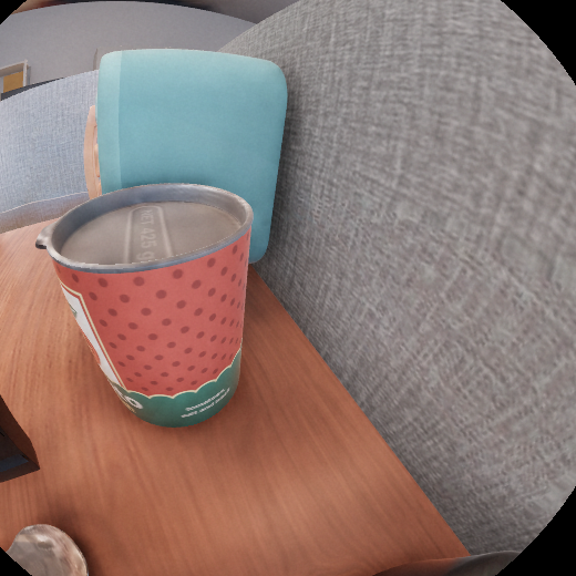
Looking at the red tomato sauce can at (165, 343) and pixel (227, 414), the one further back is pixel (227, 414).
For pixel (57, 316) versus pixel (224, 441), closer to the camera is pixel (224, 441).
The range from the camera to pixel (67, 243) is 59 mm.
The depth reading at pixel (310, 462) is 90 mm.
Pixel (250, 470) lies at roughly 83 mm from the camera.
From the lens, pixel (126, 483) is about 64 mm away.
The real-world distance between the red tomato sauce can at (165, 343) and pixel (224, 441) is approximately 59 mm.
